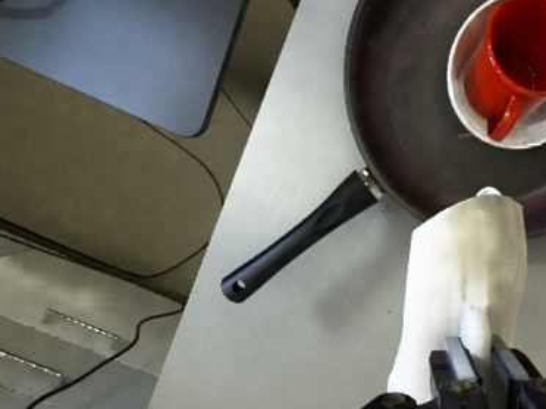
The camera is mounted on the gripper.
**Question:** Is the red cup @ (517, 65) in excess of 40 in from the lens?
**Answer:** no

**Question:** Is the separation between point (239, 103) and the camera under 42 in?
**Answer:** no

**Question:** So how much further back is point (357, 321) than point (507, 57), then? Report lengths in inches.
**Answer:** Estimated 2.9 in.

